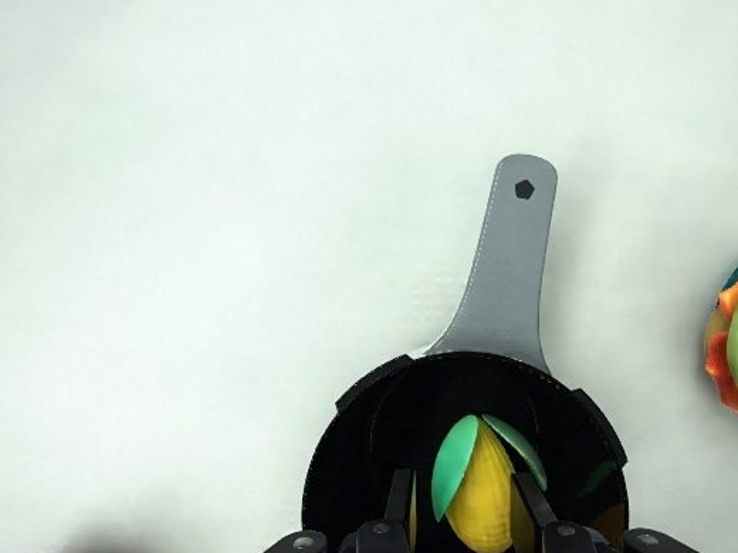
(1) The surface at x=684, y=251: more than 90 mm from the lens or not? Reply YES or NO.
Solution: YES
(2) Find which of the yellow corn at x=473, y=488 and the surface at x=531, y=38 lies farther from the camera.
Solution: The surface at x=531, y=38
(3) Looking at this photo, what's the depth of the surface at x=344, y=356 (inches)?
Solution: 9.4 in
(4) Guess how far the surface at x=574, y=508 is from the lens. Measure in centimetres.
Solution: 17.6 cm
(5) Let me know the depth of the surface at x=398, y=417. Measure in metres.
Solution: 0.230 m
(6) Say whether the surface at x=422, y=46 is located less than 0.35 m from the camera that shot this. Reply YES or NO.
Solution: YES
